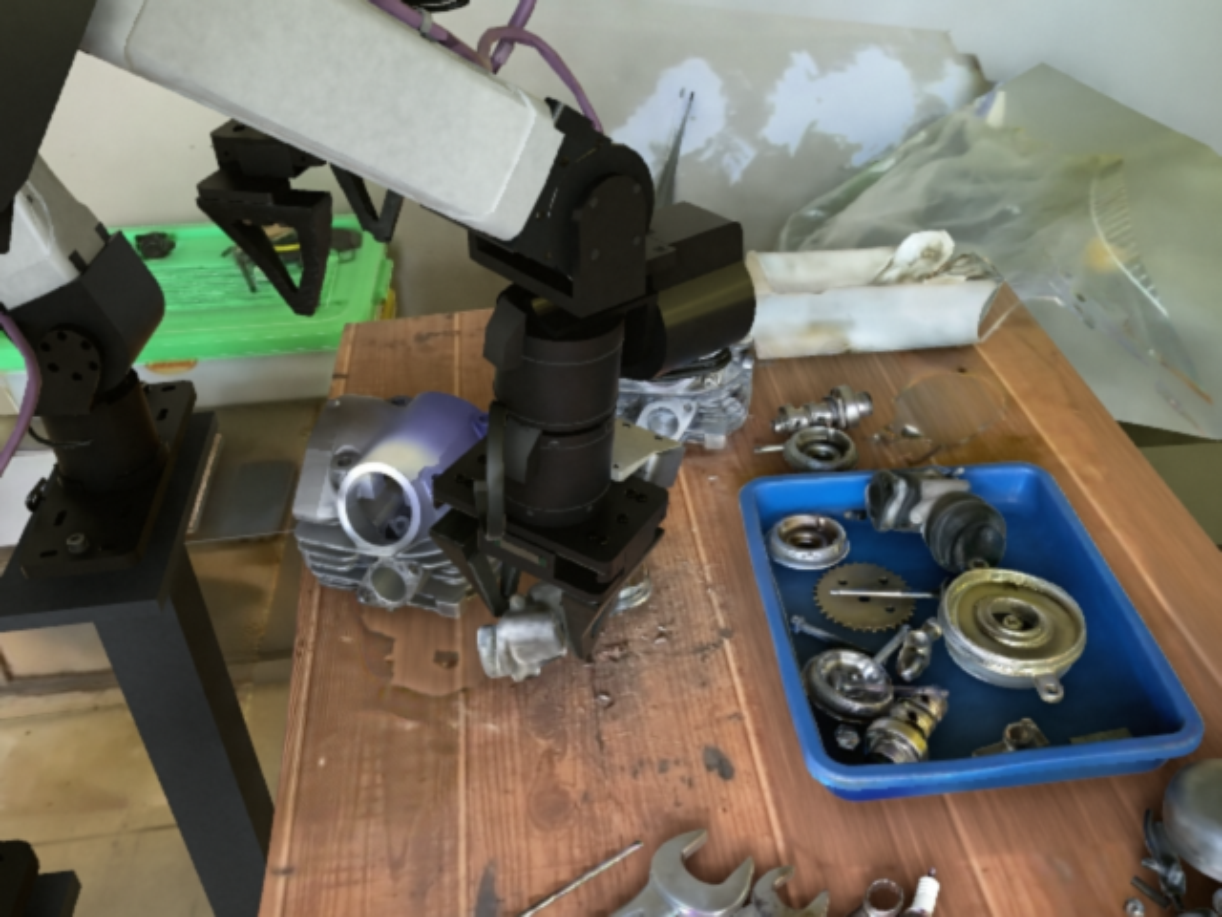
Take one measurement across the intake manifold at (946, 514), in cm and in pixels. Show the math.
True span ≈ 8.5 cm
Edges: (872, 477), (1006, 545)
Span in the image = √((1006 - 872)² + (545 - 477)²) = 150 px
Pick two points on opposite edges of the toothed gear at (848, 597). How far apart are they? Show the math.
True span ≈ 5.1 cm
Edges: (815, 597), (906, 597)
Span in the image = 906 - 815 = 91 px
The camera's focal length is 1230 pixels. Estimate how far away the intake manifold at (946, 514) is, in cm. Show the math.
Depth = focal length × true span / span in the image = 1230 × 8.5 / 150 = 69.7 cm
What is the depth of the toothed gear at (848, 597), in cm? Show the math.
Depth = focal length × true span / span in the image = 1230 × 5.1 / 91 = 68.9 cm
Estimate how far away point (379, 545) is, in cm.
68.9
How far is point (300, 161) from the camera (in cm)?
61.7
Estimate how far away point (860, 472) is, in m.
0.75
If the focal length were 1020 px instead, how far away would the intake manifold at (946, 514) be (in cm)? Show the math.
Depth = focal length × true span / span in the image = 1020 × 8.5 / 150 = 57.8 cm
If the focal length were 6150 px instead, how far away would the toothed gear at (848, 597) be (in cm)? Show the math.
Depth = focal length × true span / span in the image = 6150 × 5.1 / 91 = 344.7 cm
